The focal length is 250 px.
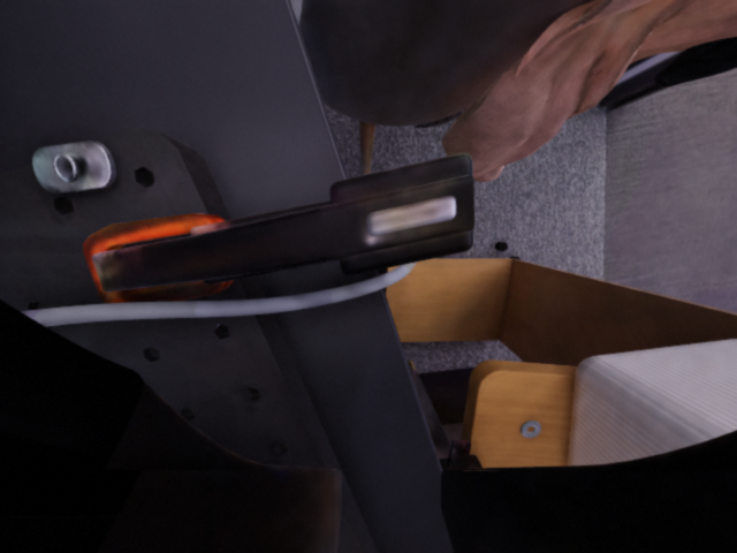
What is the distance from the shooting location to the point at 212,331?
83 mm

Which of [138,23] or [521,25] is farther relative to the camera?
[521,25]

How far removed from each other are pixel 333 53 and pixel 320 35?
20mm

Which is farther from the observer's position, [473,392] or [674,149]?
[674,149]

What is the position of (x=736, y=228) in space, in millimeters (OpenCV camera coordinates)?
(1336, -174, 906)

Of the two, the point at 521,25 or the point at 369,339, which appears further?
the point at 521,25

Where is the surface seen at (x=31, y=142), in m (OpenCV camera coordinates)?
(-0.107, -0.043, 0.079)

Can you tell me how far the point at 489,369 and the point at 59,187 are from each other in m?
0.284

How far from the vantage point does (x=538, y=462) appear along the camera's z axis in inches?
9.99

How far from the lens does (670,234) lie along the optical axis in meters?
0.902

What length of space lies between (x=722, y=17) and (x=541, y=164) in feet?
2.721

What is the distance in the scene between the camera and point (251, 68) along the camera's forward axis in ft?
0.253

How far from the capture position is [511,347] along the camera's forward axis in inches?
33.76

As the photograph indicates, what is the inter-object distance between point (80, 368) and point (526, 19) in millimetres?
245

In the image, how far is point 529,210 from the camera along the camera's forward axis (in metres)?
0.868

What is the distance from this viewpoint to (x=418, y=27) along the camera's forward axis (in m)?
0.162

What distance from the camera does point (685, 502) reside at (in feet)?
0.061

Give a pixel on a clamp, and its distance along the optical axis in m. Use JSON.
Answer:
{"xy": [442, 205], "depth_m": 0.047}
